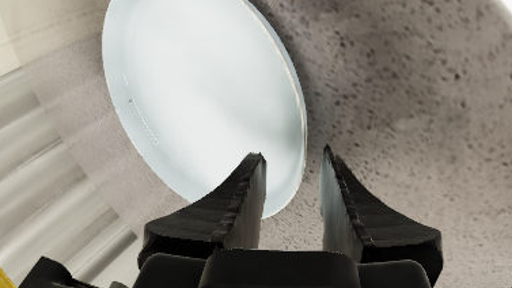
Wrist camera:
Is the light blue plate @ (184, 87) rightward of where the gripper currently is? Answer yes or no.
No.
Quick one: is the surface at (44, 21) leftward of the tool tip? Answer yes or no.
Yes.
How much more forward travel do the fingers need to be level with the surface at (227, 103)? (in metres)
0.049 m from the fingertips.
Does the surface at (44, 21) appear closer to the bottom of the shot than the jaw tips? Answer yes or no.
No.
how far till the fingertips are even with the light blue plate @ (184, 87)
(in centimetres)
6.4 cm more.
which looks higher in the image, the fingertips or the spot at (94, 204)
The fingertips are higher in the image.
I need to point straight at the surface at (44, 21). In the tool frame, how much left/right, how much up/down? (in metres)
Shift 0.332 m left and 0.081 m up.
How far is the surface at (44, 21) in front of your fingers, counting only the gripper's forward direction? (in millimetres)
Roughly 182 mm.
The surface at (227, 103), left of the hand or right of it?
I'd say left.
